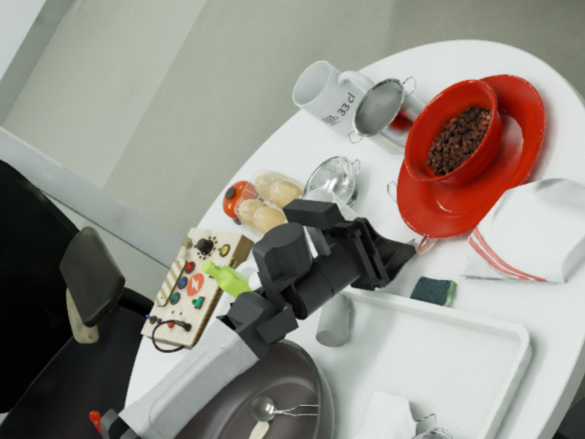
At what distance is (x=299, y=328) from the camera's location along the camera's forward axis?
2.273 metres

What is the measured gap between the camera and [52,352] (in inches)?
128.14

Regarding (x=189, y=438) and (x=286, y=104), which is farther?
(x=286, y=104)

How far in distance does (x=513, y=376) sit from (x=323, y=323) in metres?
0.364

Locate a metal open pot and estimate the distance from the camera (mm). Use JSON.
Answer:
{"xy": [377, 121], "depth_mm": 2346}

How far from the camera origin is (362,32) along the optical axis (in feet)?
12.849

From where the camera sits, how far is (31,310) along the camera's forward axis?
320.4 cm

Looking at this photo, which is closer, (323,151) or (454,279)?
(454,279)

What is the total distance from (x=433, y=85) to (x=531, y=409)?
630mm

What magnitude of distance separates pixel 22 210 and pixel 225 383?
1.294 metres

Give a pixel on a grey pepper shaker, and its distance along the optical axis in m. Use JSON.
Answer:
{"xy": [331, 316], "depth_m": 2.171}

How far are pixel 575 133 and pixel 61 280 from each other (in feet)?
4.820

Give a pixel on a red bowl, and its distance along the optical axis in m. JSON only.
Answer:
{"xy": [435, 112], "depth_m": 2.223}

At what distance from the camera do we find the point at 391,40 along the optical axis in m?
3.806

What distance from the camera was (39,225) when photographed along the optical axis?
3225mm

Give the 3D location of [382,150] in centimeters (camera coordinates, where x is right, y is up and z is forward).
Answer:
(13.5, 10.4, 234.9)

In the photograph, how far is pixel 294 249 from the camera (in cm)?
200.7

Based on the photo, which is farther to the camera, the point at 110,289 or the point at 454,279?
the point at 110,289

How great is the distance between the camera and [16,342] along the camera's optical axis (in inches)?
125.93

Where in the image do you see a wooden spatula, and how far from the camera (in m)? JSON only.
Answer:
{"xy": [259, 431], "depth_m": 2.211}

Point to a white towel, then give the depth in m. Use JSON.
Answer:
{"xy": [553, 242], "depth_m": 1.933}

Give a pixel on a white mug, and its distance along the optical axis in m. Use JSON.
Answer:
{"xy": [322, 92], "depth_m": 2.362}

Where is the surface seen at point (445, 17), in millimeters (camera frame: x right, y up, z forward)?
(361, 474, 3689)
